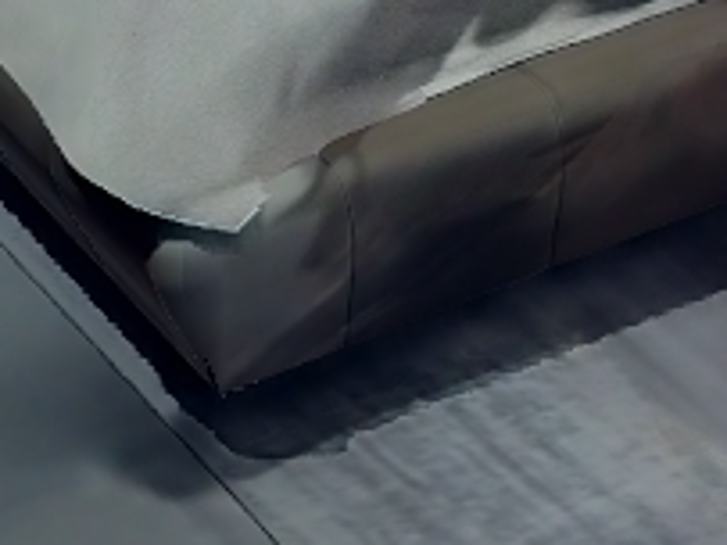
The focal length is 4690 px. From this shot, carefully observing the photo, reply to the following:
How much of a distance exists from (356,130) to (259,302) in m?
0.194

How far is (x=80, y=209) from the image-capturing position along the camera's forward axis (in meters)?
4.546

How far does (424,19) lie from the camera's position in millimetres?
4510

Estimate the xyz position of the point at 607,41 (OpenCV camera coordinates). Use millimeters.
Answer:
(237, -225, 4568)

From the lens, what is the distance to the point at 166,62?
4415mm

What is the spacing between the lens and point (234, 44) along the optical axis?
442.5 centimetres

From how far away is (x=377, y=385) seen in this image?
4566mm

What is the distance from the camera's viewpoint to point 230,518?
4421 mm

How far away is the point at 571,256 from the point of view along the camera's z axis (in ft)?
15.211

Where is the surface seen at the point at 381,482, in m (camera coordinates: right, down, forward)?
(0.017, 0.198, 4.432)

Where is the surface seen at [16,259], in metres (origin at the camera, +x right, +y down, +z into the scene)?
(-0.357, -0.013, 4.820)

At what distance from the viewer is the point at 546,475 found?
14.491 feet

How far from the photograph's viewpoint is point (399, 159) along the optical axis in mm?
4440
